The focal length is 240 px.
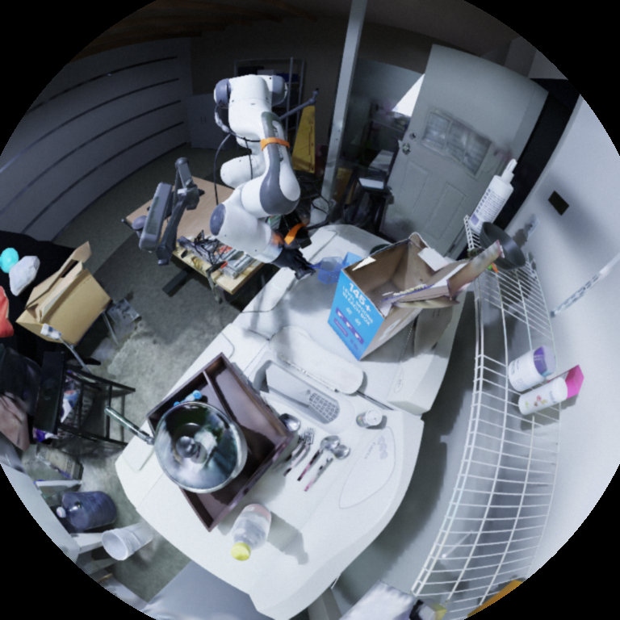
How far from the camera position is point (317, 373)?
0.646m

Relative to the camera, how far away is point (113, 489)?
92.7cm

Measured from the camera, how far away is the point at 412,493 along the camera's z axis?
0.825 m

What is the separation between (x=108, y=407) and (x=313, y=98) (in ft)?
4.686

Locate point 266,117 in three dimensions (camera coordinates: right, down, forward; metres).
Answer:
(-0.096, -0.419, 0.395)

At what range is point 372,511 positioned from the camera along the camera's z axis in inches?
14.04

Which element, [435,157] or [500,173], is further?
[435,157]

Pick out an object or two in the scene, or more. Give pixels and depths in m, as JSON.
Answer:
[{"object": "white tub", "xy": [525, 377], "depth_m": 0.334}, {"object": "blue washing powder box", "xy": [363, 312], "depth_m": 0.557}, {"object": "white washing machine", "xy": [286, 277], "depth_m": 0.889}]

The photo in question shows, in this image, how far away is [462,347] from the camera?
106.8cm

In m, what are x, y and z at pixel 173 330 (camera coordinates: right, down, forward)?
(-1.077, 0.163, 1.675)

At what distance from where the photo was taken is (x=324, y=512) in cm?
43.2

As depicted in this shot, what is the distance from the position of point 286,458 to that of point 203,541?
35.1 centimetres

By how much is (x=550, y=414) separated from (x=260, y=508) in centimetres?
80.4

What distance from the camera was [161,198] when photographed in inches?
13.73

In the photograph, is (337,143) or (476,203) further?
(337,143)

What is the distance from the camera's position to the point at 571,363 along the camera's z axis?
0.356m

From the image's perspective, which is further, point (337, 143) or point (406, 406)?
point (337, 143)

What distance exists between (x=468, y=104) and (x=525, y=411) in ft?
6.662
